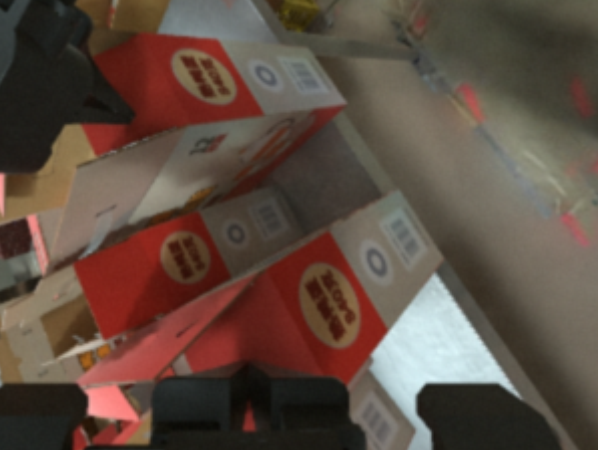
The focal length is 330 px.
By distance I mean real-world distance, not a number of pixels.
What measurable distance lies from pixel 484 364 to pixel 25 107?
1.451 ft

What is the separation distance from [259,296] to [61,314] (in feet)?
1.398

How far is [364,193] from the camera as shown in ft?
1.330

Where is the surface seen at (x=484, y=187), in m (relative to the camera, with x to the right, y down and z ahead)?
(0.514, -0.124, 1.069)

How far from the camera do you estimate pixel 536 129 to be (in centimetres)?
95.3

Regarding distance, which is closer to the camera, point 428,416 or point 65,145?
point 428,416

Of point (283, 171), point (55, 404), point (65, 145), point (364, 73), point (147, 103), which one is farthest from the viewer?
point (364, 73)

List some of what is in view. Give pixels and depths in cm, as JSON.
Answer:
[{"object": "red box", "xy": [384, 270], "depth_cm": 30.1}]

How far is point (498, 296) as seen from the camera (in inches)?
45.78

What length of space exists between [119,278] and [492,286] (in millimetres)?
1146

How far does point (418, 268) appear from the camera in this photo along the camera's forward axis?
1.109 feet

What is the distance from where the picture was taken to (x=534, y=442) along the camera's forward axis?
0.116m

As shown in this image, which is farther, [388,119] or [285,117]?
[388,119]

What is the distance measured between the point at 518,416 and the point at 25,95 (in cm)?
17.1

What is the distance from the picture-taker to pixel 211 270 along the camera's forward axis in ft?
1.166

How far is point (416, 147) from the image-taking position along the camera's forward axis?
1.132 m

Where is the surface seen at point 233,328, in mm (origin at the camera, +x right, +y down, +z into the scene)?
(-42, 59, 202)

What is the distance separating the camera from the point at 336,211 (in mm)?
436
